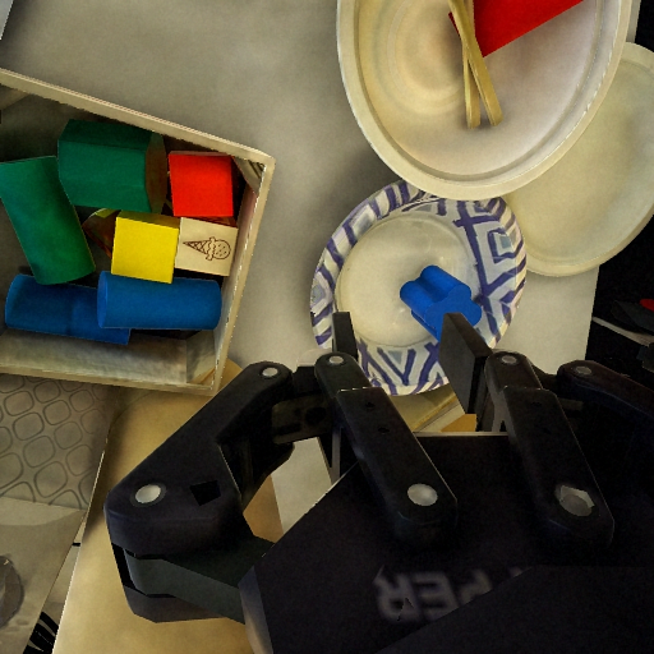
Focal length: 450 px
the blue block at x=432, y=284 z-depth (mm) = 303
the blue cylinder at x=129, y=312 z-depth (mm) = 224
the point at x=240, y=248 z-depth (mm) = 234
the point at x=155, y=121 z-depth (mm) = 188
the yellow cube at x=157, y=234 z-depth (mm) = 223
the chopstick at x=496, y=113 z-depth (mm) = 267
